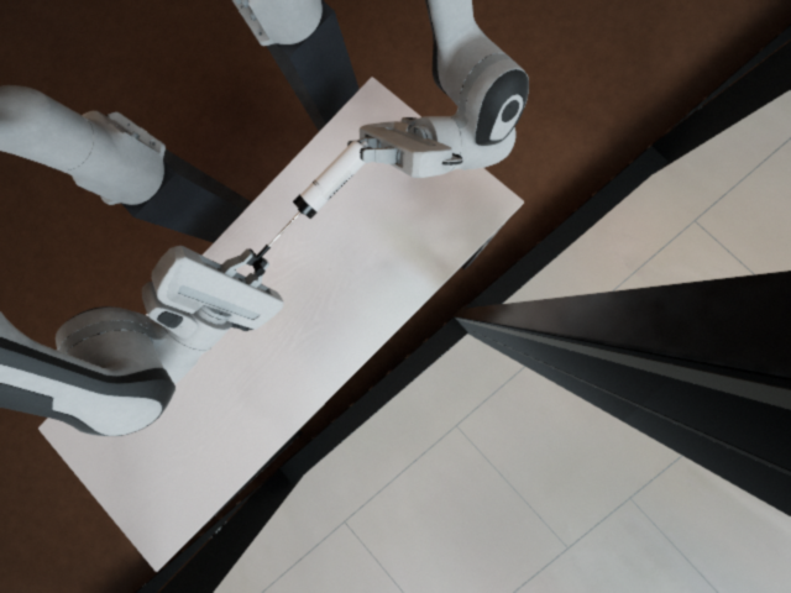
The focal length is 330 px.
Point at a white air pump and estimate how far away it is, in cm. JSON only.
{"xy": [330, 179], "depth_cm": 49.0}
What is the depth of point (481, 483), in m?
1.43
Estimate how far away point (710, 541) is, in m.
1.32
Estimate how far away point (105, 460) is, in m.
0.79
